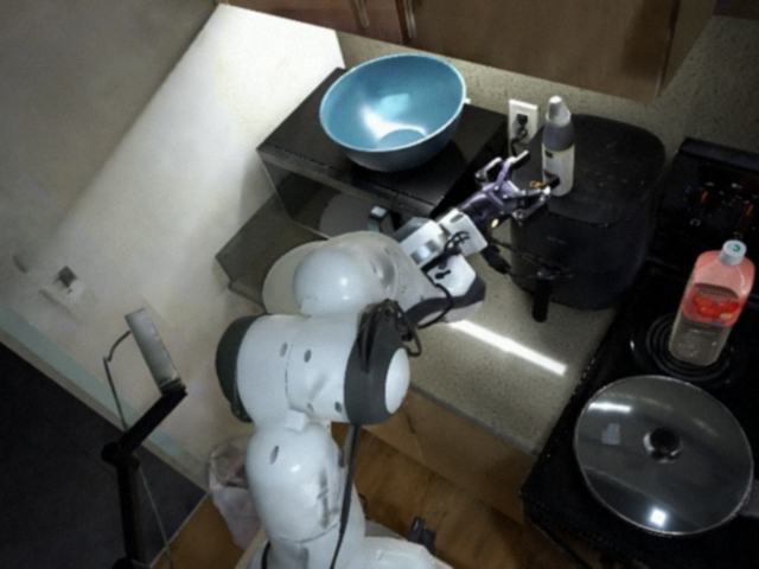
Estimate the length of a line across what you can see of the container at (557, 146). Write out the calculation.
Physical size ≈ 5.1 cm
Opposite edges: (543, 146), (573, 147)
Size in pixels = √((573 - 543)² + (147 - 146)²) = 30 px
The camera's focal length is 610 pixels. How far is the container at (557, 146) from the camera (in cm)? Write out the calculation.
Depth = focal length · physical size / size in pixels = 610 · 5.1 / 30 = 103.7 cm
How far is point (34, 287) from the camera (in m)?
1.134
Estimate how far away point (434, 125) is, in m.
1.310
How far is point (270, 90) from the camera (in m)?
1.429
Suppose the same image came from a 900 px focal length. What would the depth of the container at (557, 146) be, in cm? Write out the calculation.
Depth = focal length · physical size / size in pixels = 900 · 5.1 / 30 = 153.0 cm
